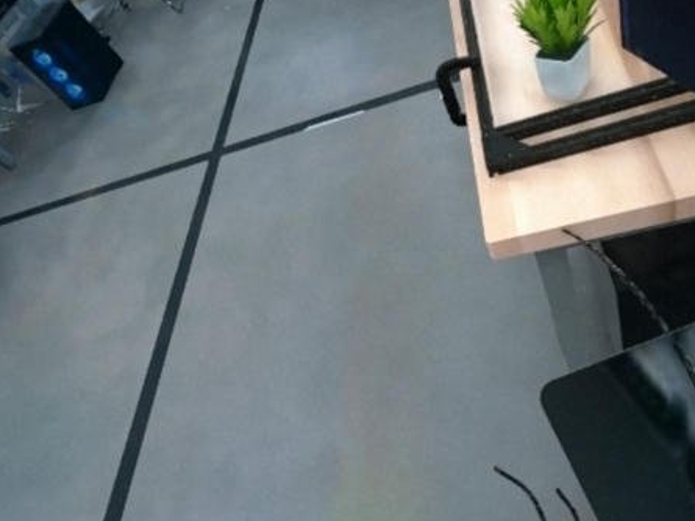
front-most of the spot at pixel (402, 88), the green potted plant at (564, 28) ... the green potted plant at (564, 28)
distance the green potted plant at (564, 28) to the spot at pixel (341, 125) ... 1.8 metres
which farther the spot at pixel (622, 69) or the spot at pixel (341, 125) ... the spot at pixel (341, 125)
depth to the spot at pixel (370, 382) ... 1.6 metres
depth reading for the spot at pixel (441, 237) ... 1.7 metres
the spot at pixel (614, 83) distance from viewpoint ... 0.7 metres
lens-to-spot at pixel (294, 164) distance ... 2.3 metres
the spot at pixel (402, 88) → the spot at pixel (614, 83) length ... 1.7 metres
